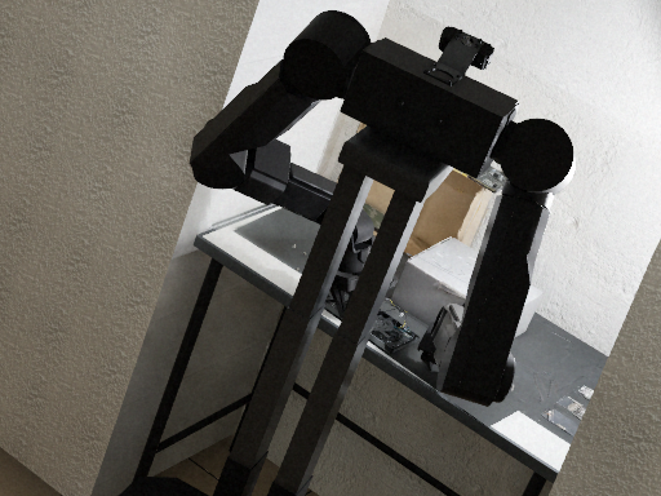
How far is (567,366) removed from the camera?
3319mm

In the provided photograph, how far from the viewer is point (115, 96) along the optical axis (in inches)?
127.70

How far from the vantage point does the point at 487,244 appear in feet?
8.631

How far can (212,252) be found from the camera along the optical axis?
325.2 cm

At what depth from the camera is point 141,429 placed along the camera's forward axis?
3578mm

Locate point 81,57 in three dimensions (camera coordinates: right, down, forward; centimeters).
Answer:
(-50.8, -38.9, 326.6)

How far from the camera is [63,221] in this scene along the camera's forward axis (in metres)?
3.398

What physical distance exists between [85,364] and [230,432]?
0.645 meters

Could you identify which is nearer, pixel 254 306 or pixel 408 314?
pixel 408 314

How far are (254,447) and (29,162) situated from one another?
91.5 centimetres

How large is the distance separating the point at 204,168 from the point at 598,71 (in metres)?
0.840

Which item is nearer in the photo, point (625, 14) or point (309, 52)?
point (309, 52)

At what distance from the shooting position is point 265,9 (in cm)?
304.3

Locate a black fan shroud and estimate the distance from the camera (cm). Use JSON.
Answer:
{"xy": [387, 327], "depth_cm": 316.6}

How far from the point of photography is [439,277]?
3.242m

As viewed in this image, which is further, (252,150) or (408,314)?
(408,314)

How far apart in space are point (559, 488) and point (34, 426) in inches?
50.06

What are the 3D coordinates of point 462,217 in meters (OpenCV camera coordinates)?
(0.287, -0.066, 3.507)
